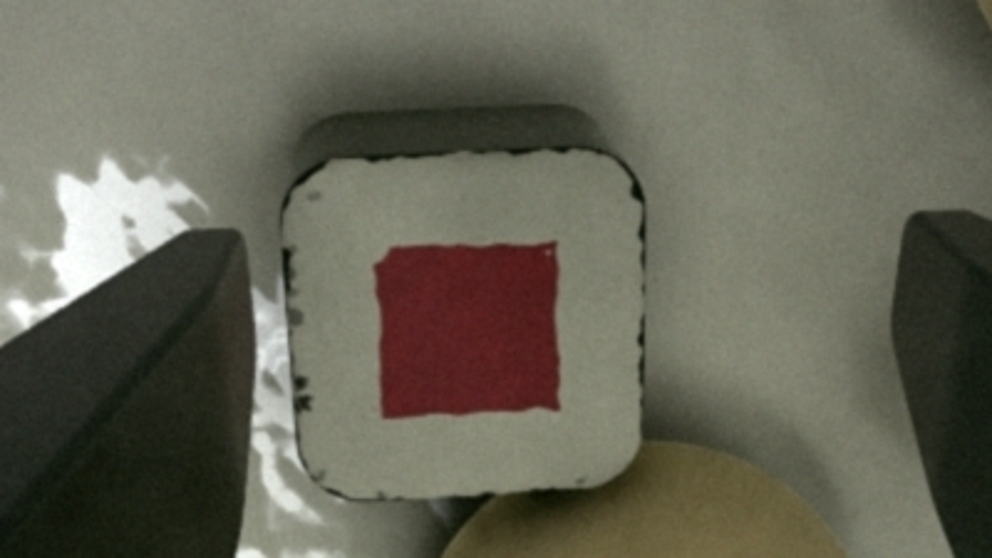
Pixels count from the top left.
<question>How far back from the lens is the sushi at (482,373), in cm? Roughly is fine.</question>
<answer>I'd estimate 18 cm.</answer>
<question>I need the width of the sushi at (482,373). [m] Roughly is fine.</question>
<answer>That'd be about 0.04 m.</answer>
